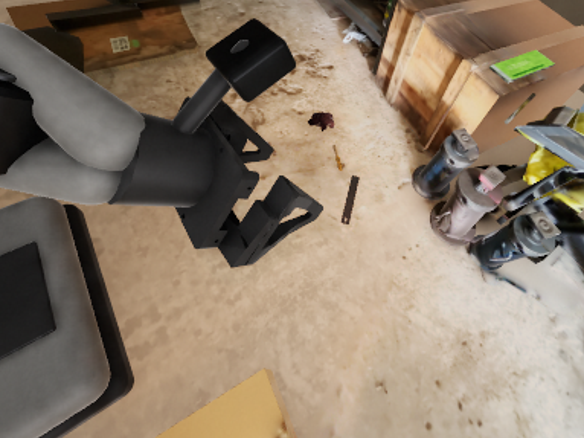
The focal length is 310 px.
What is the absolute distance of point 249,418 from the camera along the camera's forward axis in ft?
2.078

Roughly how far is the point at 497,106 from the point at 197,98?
0.908 metres

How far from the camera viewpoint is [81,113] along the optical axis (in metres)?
0.170

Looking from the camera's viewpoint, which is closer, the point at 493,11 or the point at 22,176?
the point at 22,176

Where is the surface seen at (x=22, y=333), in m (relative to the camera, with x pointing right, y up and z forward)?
(-0.459, -0.178, 0.718)

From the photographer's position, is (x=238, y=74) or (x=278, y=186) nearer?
(x=238, y=74)

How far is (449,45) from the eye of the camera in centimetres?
79.7

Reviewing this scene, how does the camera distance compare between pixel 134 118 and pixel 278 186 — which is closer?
pixel 134 118

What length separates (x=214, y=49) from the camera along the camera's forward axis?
191 millimetres

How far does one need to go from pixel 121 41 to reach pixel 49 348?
3.793ft

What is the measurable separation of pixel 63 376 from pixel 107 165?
64.5cm

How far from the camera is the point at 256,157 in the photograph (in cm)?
32.3

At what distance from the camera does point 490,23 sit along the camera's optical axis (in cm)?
84.6

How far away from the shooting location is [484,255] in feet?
2.913

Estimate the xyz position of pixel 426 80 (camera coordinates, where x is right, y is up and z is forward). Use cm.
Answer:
(47.6, 49.7, 94.4)

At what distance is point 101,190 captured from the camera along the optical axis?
0.193 meters

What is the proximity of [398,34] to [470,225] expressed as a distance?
2.350 ft

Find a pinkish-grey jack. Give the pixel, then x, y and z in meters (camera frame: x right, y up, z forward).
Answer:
[465, 214], at (0.508, 0.023, 0.823)
